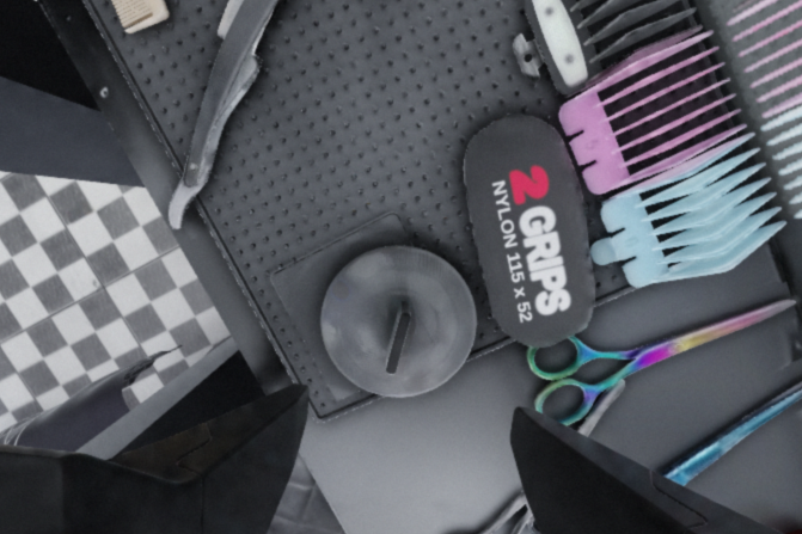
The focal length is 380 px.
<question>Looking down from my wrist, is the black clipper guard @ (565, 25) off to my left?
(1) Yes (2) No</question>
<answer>2</answer>
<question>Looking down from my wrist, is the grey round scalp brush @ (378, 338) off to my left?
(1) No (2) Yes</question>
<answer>2</answer>
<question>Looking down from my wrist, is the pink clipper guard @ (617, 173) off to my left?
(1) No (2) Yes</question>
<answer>1</answer>
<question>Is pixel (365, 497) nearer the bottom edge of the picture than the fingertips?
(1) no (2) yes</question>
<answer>2</answer>
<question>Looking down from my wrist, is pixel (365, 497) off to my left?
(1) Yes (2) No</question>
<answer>1</answer>
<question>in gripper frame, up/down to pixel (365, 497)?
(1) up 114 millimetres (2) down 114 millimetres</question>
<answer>2</answer>
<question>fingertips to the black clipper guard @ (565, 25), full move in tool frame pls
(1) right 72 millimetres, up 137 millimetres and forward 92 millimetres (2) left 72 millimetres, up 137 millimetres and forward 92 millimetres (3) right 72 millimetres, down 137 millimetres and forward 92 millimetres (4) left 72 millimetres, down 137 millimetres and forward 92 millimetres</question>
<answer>1</answer>
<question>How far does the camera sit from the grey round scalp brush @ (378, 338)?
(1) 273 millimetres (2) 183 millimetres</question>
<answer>2</answer>
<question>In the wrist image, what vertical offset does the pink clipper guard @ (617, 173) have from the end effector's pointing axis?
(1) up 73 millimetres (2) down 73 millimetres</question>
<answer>1</answer>
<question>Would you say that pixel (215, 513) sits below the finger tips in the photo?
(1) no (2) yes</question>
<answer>2</answer>
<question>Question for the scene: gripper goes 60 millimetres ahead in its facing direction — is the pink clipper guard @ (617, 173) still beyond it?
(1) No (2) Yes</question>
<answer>2</answer>
